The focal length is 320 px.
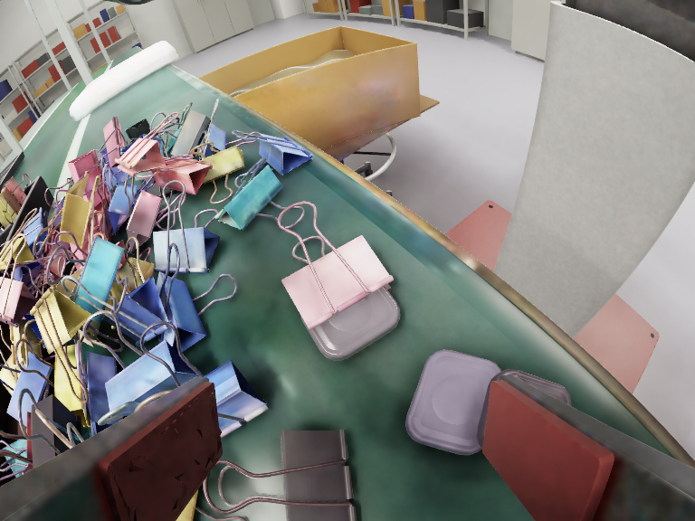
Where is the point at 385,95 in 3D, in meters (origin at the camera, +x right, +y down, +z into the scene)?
(0.104, -0.459, 0.812)

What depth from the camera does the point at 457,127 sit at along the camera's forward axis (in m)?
1.582

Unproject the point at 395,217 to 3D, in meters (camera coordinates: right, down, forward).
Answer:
(0.034, -0.030, 0.221)

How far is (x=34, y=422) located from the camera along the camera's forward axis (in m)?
0.096

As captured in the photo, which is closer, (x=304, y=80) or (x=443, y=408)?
(x=443, y=408)

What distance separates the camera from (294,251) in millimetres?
214

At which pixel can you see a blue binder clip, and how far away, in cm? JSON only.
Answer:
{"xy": [227, 382], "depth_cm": 13.5}

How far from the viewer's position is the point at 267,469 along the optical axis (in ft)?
0.439

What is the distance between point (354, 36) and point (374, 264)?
1091 millimetres

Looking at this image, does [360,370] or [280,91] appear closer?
[360,370]

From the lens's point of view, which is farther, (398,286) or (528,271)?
(528,271)

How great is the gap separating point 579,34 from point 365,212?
20.3 centimetres

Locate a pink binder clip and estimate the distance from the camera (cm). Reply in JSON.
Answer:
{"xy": [326, 282], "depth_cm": 17.2}

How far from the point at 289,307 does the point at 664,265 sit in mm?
1509

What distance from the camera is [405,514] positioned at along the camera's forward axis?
0.112 meters

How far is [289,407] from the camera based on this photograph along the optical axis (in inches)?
6.03

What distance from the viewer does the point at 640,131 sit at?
0.139 metres

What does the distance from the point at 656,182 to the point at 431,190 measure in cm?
119.5

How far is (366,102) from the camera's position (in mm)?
808
